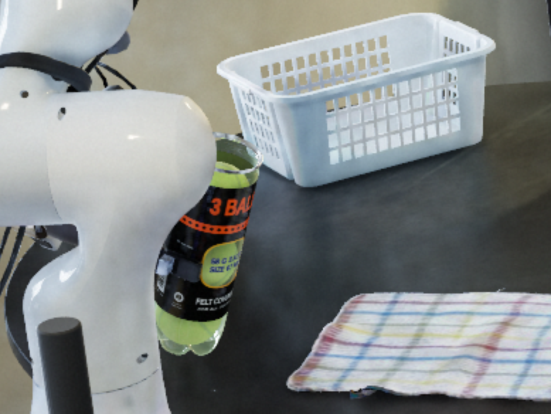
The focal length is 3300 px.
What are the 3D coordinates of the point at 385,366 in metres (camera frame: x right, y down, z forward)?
(0.107, 0.155, 3.199)

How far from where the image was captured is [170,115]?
271.8 centimetres

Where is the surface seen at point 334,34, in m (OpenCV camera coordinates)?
(0.070, -0.202, 3.862)

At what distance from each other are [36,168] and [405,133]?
1.173 metres

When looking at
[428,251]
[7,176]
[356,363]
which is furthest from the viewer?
[428,251]

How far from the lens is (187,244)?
3172mm

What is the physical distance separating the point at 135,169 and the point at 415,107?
1251 millimetres

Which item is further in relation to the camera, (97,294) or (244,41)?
(244,41)

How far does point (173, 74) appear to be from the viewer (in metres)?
4.437

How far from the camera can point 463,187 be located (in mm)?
3658

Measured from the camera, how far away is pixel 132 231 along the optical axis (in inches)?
107.75

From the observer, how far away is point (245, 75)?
3.823 m

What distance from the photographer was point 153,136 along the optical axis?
2.709 m

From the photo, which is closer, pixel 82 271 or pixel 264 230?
pixel 82 271

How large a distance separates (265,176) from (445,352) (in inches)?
23.84

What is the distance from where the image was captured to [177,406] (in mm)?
3172

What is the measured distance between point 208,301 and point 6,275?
1.261 feet
